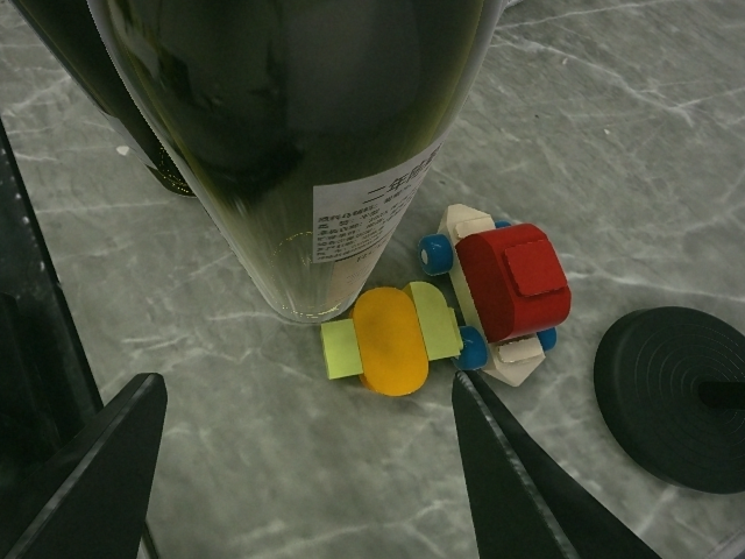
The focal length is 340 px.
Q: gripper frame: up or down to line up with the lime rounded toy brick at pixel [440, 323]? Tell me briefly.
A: The gripper should go down.
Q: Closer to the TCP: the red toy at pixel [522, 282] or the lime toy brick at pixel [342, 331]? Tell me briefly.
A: Go with the lime toy brick.
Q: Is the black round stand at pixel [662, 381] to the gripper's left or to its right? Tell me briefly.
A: Right for the black round stand.
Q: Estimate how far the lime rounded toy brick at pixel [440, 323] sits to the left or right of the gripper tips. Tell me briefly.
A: 71 millimeters to the right, more or less.
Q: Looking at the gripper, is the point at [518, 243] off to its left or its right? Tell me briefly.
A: The answer is right.
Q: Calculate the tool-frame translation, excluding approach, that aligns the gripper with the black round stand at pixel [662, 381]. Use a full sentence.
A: The gripper should go 213 millimeters to the right and 69 millimeters down.
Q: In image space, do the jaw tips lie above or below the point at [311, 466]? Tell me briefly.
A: In the picture, the jaw tips are above the point at [311, 466].
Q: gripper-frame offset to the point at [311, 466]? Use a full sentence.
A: The gripper should go 6 millimeters to the left, 113 millimeters down and 64 millimeters forward.
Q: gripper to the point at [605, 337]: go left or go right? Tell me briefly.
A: Right, judging by the image.
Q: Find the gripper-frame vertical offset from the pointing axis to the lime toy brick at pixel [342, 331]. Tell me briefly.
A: Shift 33 millimeters down.
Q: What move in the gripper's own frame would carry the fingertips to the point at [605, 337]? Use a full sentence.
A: Move the gripper 195 millimeters to the right, 56 millimeters down and 118 millimeters forward.
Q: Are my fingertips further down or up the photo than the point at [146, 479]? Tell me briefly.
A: The fingertips are further up in the photo.
